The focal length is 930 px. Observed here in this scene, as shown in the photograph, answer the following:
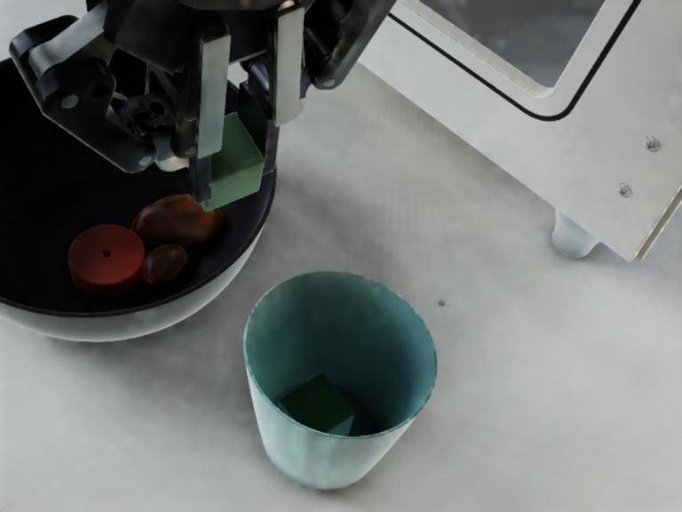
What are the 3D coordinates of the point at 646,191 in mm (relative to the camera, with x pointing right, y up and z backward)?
(136, 29, -412)

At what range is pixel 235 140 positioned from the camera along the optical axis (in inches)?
14.48

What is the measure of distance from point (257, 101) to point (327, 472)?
162 millimetres

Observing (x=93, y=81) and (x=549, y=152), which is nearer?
(x=93, y=81)

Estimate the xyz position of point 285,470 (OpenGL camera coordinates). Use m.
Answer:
(-0.025, -0.098, -0.424)

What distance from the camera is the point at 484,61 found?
17.17 inches

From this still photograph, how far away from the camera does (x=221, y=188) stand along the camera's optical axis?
0.367 metres

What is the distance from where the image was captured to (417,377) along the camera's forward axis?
15.76 inches

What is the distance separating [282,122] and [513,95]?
0.144 m

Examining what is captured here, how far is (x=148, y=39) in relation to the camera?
0.908ft

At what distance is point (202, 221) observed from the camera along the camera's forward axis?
483 mm

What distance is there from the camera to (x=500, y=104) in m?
0.444

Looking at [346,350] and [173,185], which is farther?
[173,185]

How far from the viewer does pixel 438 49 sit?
17.81 inches

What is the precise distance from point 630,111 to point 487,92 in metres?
0.077

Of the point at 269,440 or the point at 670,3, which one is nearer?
the point at 670,3

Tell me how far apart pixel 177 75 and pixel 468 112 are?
20.0cm

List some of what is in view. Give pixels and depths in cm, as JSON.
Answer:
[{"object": "red cylinder", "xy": [106, 254], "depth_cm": 47.5}, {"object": "teal cup", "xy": [302, 332], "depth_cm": 42.9}]
